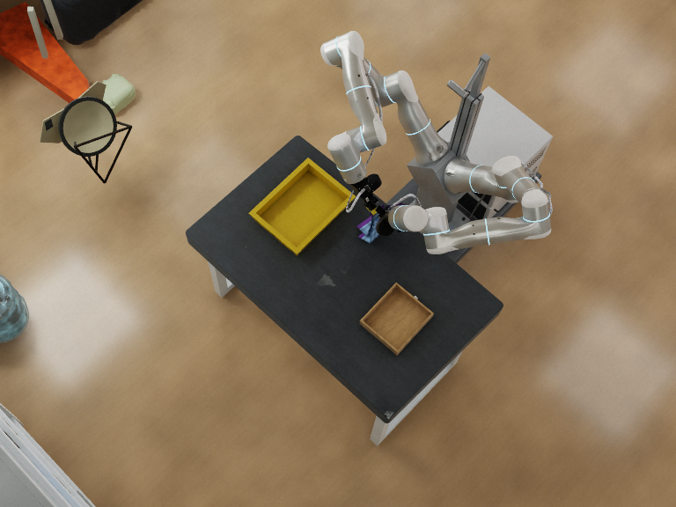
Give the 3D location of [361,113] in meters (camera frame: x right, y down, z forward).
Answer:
(0.093, -0.558, 3.733)

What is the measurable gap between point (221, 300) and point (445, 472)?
55.36 inches

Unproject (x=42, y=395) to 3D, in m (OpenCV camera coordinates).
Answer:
(-1.436, 0.691, 4.565)

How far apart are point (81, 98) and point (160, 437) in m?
1.661

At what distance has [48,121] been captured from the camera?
4.402m

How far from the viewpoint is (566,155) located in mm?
5210

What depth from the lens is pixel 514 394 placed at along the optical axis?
4644 mm

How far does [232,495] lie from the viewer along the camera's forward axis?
14.445ft

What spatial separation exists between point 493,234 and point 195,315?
1.815 meters

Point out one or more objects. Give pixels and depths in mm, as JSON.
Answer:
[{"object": "box", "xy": [412, 316], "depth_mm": 3979}, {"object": "tub", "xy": [304, 222], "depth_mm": 4142}]

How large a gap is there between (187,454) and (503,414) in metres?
1.548

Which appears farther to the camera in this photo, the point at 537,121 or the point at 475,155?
the point at 537,121

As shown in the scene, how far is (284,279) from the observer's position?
13.234ft

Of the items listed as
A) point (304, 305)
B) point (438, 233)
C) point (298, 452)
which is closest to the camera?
point (438, 233)

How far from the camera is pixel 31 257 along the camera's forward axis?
485.8 centimetres

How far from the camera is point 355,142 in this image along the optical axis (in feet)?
12.076

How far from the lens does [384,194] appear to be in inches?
199.78

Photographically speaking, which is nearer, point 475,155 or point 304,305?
point 304,305
